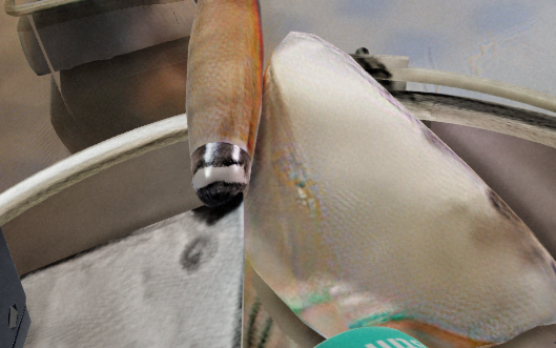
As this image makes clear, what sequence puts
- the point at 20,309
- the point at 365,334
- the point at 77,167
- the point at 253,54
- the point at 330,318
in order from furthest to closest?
the point at 77,167 > the point at 253,54 > the point at 330,318 > the point at 365,334 > the point at 20,309

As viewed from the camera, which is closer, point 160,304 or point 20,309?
point 20,309

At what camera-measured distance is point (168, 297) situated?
221 millimetres

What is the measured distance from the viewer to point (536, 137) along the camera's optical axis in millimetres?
279

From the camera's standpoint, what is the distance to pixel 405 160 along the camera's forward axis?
0.896 ft

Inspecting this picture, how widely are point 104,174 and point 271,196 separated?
7.9cm

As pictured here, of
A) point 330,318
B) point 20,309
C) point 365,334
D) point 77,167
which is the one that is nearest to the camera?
point 20,309

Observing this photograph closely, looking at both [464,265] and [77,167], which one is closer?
[464,265]

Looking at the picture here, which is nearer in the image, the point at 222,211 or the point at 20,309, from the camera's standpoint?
the point at 20,309

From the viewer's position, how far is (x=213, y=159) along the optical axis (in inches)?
9.24

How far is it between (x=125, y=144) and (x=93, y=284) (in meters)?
0.076

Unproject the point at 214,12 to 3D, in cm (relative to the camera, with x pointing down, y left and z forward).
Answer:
(-5.6, 2.2, 27.8)

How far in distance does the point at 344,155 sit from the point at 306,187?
18 mm

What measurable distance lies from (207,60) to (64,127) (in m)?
0.449

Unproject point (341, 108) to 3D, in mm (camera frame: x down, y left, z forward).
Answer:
(-22, -22, 274)

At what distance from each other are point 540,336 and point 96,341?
14.2 centimetres

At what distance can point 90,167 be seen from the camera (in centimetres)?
30.4

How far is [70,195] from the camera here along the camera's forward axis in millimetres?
305

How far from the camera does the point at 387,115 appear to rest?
275 mm

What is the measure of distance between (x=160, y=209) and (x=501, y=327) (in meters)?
0.144

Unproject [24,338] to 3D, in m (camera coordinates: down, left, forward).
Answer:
(0.036, 0.055, 0.172)

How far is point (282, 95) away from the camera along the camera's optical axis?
0.276 meters

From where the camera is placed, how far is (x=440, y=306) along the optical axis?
247 millimetres
